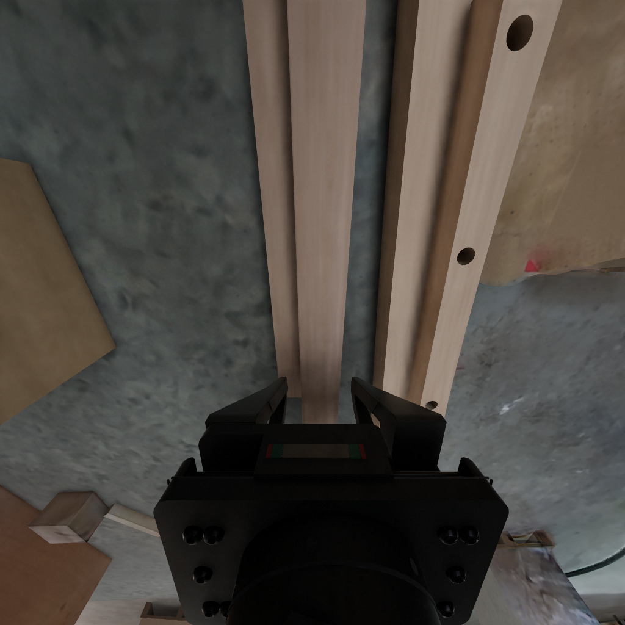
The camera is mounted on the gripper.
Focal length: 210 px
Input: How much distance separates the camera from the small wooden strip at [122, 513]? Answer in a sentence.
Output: The small wooden strip at [122, 513] sits 0.307 m from the camera.
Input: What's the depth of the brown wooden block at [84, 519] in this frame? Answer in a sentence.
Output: Looking through the camera, the brown wooden block at [84, 519] is about 0.281 m away.
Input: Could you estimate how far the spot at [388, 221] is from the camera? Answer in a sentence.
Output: The camera is separated from the spot at [388, 221] by 0.136 m.
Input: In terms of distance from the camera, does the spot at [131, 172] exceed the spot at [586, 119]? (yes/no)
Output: no
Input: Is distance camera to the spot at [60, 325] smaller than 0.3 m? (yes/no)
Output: yes
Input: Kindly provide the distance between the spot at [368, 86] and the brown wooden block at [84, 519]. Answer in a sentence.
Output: The 3D distance between the spot at [368, 86] and the brown wooden block at [84, 519] comes to 0.558 m.
